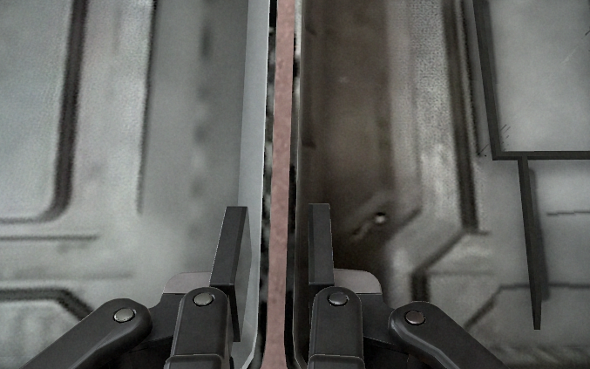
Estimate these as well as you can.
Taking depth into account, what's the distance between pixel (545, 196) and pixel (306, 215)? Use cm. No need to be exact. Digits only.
9
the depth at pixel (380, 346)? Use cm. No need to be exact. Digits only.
13
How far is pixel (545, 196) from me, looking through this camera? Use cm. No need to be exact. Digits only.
21
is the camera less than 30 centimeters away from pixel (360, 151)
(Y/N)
Y
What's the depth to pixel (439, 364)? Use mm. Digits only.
123
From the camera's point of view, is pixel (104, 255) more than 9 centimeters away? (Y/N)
Y
